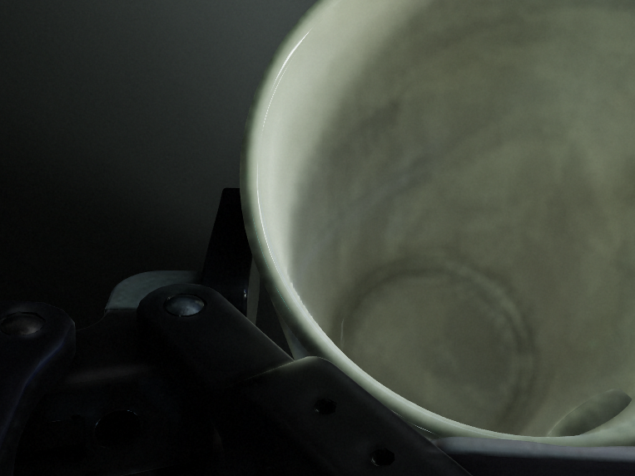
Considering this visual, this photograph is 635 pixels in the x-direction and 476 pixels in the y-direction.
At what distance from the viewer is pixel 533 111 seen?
18.3 centimetres

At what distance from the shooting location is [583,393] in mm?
188

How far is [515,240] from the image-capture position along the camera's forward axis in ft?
0.722

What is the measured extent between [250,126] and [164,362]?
0.040 m

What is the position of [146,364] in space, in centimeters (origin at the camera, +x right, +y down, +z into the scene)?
(-2.1, 1.5, 11.4)

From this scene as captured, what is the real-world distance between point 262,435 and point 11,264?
13.7cm

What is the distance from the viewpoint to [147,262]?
23.7 centimetres

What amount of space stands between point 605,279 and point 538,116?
3.8 cm

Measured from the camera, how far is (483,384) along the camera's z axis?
22.9 cm

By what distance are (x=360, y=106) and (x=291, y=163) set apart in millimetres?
24

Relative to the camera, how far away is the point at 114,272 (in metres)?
0.231

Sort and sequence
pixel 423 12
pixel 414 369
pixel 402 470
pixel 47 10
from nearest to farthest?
pixel 402 470 < pixel 423 12 < pixel 47 10 < pixel 414 369

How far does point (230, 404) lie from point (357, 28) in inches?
3.00

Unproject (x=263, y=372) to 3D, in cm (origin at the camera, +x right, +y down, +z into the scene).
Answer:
(-0.6, 1.5, 10.4)

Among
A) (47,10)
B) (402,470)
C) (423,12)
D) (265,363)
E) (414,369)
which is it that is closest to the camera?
(402,470)

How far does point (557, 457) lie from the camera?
0.101m

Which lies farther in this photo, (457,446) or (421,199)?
(421,199)

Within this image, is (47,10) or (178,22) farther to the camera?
(178,22)

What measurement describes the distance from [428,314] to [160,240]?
7.0 cm

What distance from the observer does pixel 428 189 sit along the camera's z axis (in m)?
0.214

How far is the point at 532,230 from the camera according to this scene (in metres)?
0.213

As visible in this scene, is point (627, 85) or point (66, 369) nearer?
point (66, 369)

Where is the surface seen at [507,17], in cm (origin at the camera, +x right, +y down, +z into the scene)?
(3.3, -3.8, 16.2)
